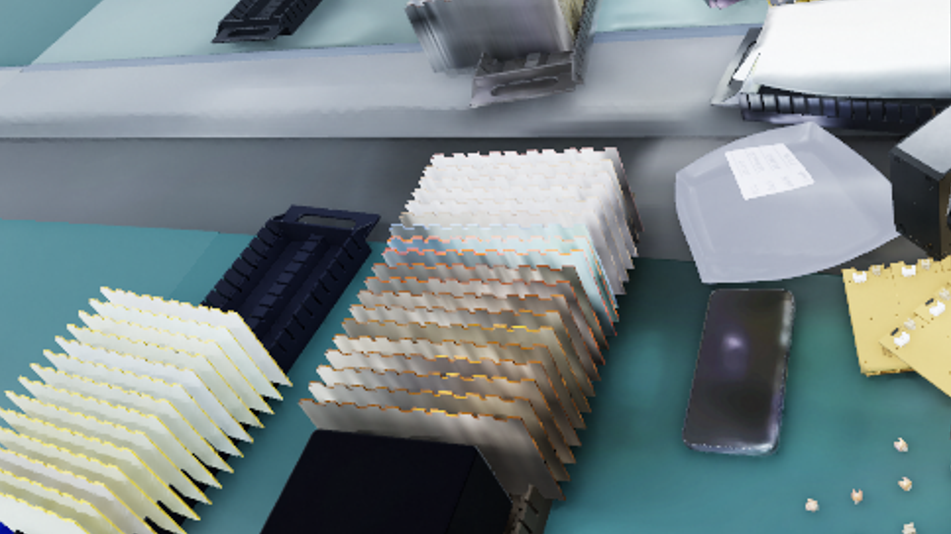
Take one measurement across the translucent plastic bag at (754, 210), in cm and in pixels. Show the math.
Physical span ≈ 19.5 cm
Edges: (684, 231), (882, 175)
Span in the image = √((882 − 684)² + (231 − 175)²) = 206 px
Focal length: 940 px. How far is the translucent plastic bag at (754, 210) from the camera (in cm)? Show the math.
Depth = focal length × physical span ÷ span in the image = 940 × 19.5 ÷ 206 = 89.0 cm
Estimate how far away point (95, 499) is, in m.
0.796
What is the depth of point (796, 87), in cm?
100.5
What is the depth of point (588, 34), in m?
1.230
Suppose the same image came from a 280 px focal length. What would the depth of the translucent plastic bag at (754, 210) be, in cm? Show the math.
Depth = focal length × physical span ÷ span in the image = 280 × 19.5 ÷ 206 = 26.5 cm
